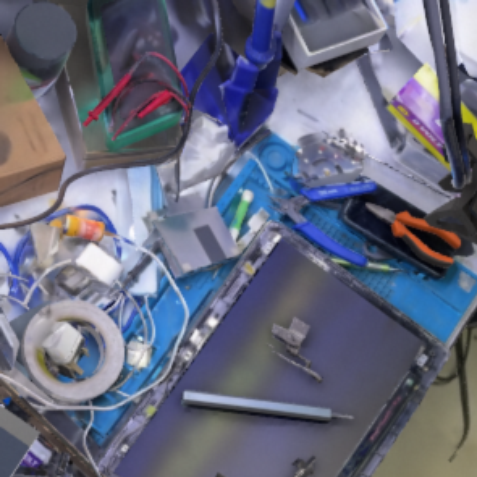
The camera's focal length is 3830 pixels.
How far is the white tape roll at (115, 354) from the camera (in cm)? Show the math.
True span ~ 11.7 cm
Edges: (35, 313), (109, 387)
Apparent span = sqrt((109 - 35)**2 + (387 - 313)**2) = 105 px
Depth = focal length * true span / apparent span = 3830 * 11.7 / 105 = 426.8 cm
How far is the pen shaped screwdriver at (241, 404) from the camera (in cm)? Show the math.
True span ~ 20.5 cm
Edges: (181, 397), (353, 418)
Apparent span = sqrt((353 - 181)**2 + (418 - 397)**2) = 173 px
Depth = focal length * true span / apparent span = 3830 * 20.5 / 173 = 453.8 cm
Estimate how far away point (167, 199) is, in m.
4.447
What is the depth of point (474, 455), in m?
5.320
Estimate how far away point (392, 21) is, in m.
4.625
